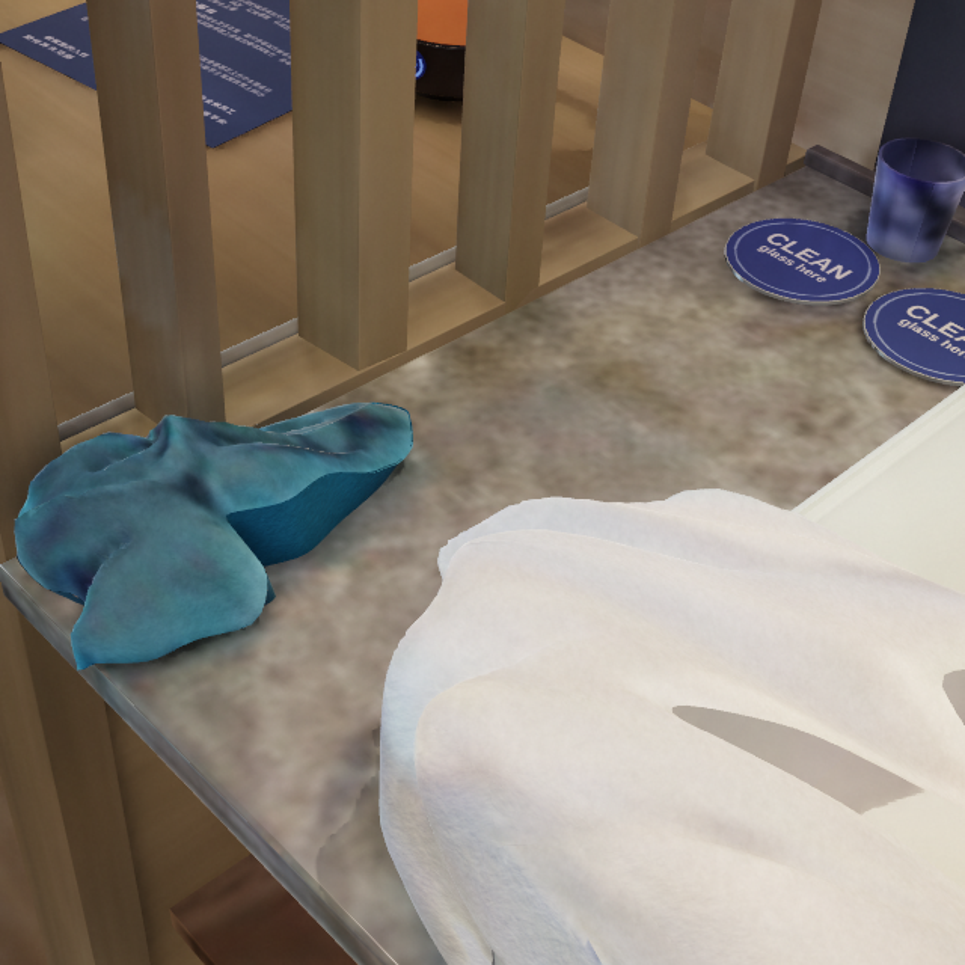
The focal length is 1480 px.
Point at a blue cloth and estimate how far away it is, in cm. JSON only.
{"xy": [242, 499], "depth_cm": 58.2}
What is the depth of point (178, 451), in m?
0.571
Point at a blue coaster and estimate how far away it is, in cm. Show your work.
Location: (834, 269)
Edge pixels: (725, 250), (880, 273)
Apparent size = √((880 − 725)² + (273 − 250)²) = 157 px
True size ≈ 8.3 cm
Distance = focal length × true size ÷ apparent size = 1480 × 8.3 ÷ 157 = 78.2 cm
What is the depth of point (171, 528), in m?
0.566
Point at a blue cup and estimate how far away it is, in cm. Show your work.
Location: (911, 232)
Edge pixels: (908, 262), (926, 138)
Apparent size = √((926 − 908)² + (262 − 138)²) = 125 px
True size ≈ 6.8 cm
Distance = focal length × true size ÷ apparent size = 1480 × 6.8 ÷ 125 = 80.5 cm
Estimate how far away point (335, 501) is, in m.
0.623
